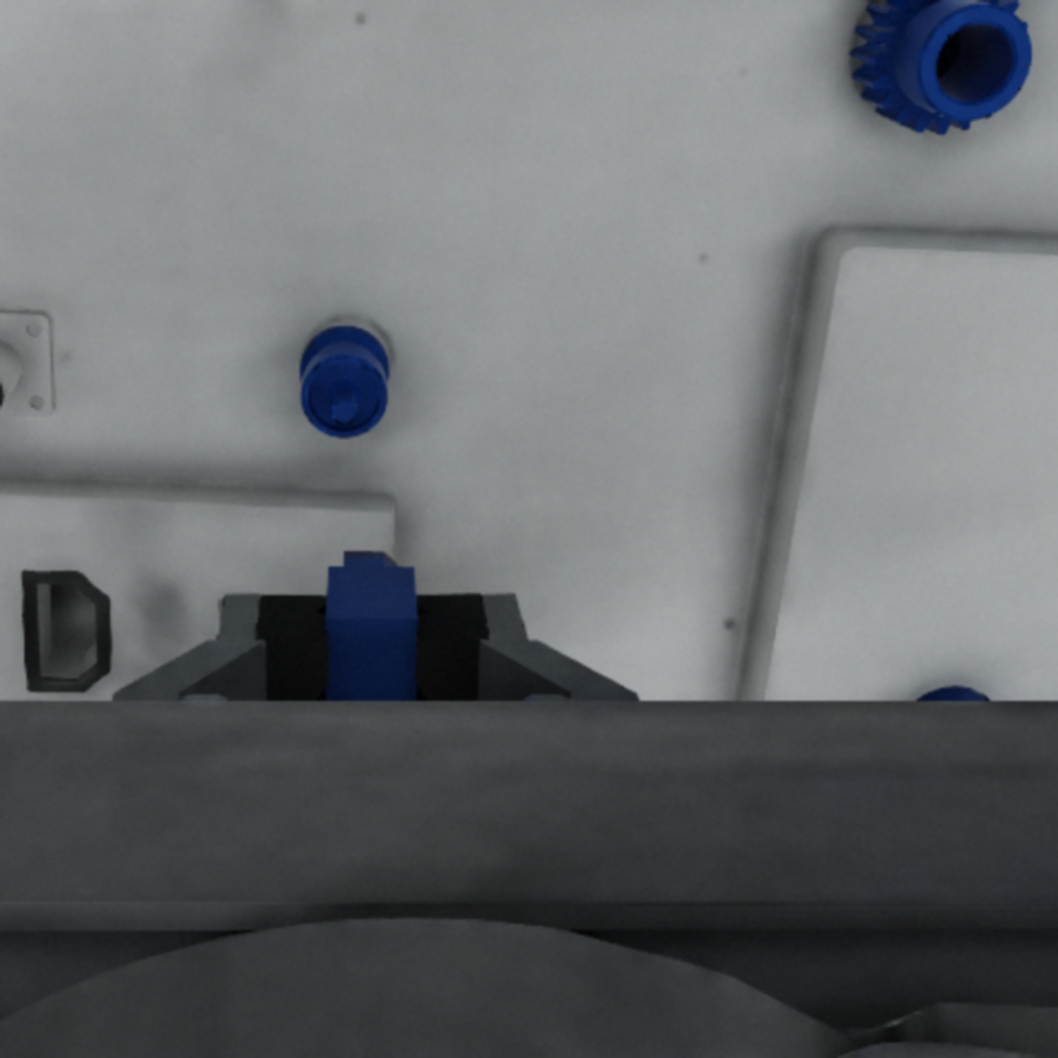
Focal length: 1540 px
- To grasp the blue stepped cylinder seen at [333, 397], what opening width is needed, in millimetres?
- I'd put it at 14mm.
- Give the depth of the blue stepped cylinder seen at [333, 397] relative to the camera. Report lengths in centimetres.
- 23.7cm, roughly.
